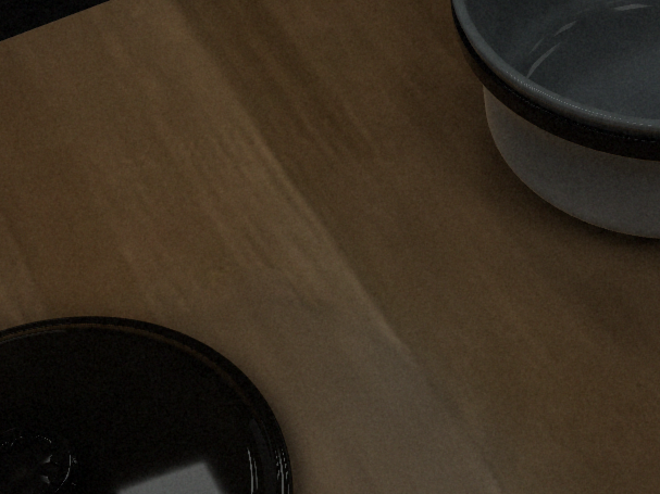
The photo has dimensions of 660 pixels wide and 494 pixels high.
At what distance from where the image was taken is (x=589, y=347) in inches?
15.23

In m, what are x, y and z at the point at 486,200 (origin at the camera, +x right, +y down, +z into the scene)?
(0.045, -0.014, 0.425)

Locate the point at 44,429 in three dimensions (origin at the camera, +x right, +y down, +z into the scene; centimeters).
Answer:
(-6.9, 4.4, 35.8)

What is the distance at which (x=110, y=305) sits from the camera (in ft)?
1.360

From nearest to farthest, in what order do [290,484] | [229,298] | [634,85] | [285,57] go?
[290,484] < [229,298] < [634,85] < [285,57]

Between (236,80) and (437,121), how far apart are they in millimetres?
68

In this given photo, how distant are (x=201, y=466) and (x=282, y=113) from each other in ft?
0.449

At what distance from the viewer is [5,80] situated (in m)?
0.482

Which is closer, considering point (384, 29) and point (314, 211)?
point (314, 211)

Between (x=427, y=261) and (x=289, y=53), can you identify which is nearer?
(x=427, y=261)

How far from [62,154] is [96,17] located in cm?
6.4

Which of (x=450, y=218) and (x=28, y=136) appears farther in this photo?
(x=28, y=136)

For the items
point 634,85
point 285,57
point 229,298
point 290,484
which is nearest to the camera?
point 290,484

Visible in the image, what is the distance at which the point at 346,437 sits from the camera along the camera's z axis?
377 millimetres

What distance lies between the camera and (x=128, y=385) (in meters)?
0.380

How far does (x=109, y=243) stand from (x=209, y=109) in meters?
0.060

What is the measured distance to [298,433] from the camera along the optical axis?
379 mm

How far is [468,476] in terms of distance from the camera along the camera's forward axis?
36.5cm

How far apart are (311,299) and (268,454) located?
57 mm

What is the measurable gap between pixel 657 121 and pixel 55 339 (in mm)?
167

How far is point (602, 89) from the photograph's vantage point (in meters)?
0.447

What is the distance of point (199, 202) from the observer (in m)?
0.437

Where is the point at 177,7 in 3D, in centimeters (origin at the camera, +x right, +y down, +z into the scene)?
(-5.1, -8.1, 49.8)
